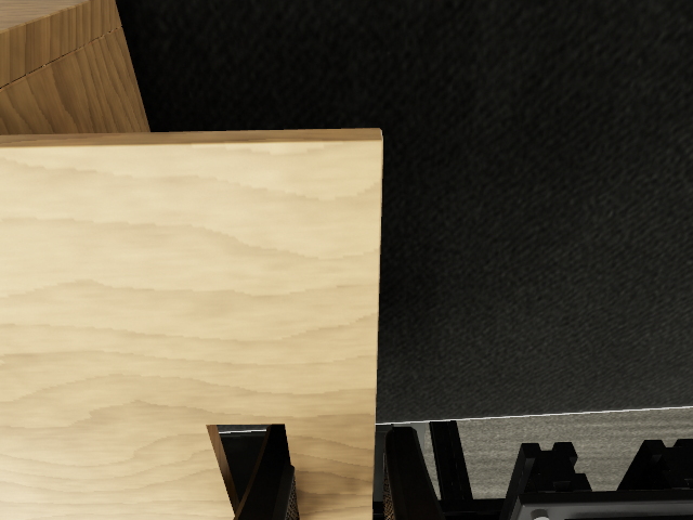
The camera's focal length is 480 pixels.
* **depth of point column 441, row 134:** 6in
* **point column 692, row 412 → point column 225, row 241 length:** 70in
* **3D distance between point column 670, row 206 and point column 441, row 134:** 3in
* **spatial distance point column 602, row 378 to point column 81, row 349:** 8in
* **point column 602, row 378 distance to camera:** 8in
